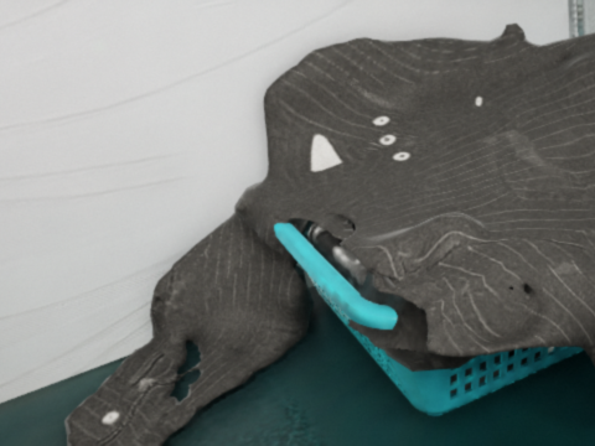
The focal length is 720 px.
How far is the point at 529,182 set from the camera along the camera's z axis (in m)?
0.435

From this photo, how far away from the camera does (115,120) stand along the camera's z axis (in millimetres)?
559

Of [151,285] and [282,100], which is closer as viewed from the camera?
[282,100]

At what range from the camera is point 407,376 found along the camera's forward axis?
0.430 meters

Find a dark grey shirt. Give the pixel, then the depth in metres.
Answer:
(515, 150), 0.469 metres

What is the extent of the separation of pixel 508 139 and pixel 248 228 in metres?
0.207

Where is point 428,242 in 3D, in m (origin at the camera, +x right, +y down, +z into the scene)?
(0.072, 0.011, 0.393)

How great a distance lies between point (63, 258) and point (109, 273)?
3.9cm

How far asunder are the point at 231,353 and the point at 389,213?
0.555 ft

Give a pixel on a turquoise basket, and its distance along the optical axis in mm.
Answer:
(422,395), 439 mm

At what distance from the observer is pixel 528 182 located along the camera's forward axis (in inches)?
17.13

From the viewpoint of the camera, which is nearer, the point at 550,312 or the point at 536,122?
the point at 550,312

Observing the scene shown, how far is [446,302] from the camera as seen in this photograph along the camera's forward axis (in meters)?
0.356

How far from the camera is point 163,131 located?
575 mm

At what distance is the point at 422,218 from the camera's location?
1.434 feet

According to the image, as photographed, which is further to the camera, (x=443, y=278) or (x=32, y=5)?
(x=32, y=5)

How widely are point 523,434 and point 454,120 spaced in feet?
0.761

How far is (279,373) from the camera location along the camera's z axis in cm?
53.5

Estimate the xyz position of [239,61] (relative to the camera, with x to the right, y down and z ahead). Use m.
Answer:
(-0.046, -0.129, 0.576)
